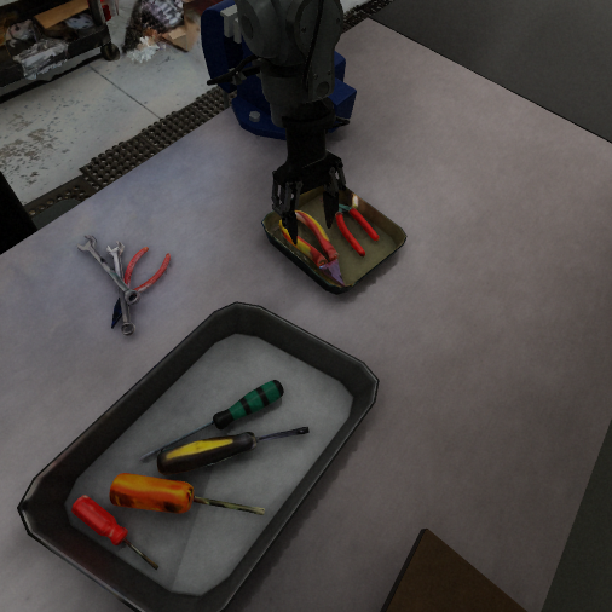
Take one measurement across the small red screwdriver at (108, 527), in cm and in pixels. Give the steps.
Physical size ≈ 11.5 cm
Edges: (76, 501), (158, 567)
Apparent size = √((158 - 76)² + (567 - 501)²) = 105 px
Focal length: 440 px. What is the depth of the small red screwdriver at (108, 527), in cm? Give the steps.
Depth = focal length · physical size / apparent size = 440 · 11.5 / 105 = 48.2 cm
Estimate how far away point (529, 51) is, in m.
1.152
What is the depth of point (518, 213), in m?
0.838
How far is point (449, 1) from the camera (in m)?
1.244
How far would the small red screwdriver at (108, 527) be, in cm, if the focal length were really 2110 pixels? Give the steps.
Depth = focal length · physical size / apparent size = 2110 · 11.5 / 105 = 231.1 cm
